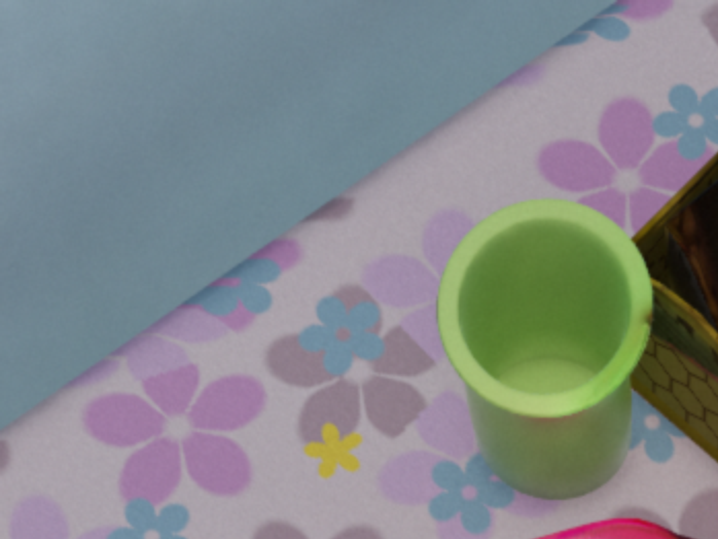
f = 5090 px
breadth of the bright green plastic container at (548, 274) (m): 0.11
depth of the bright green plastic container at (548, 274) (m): 2.90
